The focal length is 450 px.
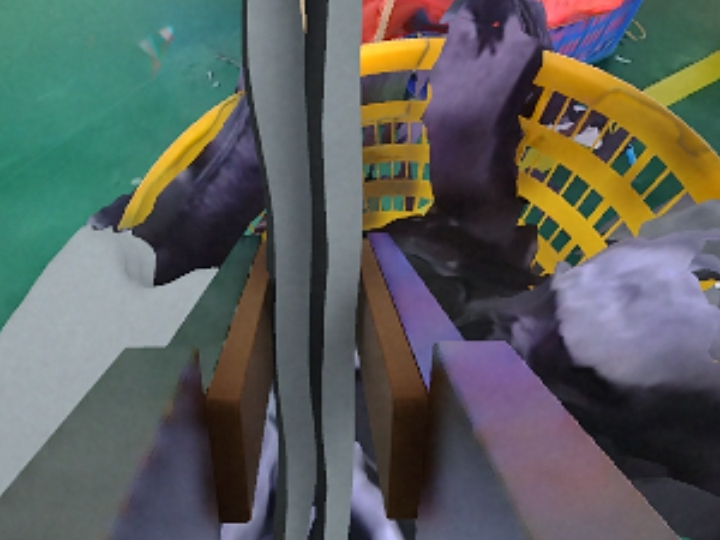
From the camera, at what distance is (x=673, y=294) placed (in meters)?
0.313

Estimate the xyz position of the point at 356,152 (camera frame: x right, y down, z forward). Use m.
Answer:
(-0.001, -0.015, 0.058)

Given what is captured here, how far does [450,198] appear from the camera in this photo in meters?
0.545

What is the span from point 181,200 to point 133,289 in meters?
0.142

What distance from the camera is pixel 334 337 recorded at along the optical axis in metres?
0.064

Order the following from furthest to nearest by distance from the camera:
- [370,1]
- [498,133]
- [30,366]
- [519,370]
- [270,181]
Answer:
[370,1]
[498,133]
[30,366]
[270,181]
[519,370]

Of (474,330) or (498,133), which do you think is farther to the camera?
(498,133)

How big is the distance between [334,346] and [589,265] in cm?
33.4

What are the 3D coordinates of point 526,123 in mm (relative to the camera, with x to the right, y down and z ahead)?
(162, -146, 464)

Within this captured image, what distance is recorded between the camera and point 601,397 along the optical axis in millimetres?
357

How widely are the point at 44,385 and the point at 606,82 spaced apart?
0.468 meters

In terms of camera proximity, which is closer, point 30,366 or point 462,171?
point 30,366

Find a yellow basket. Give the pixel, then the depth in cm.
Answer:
(627, 114), 39.4 cm

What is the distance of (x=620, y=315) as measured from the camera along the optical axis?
33.8cm

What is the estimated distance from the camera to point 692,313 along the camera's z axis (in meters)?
0.305

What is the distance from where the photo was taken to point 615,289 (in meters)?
0.339

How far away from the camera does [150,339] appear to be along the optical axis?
240 mm

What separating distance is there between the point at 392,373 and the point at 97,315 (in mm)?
260
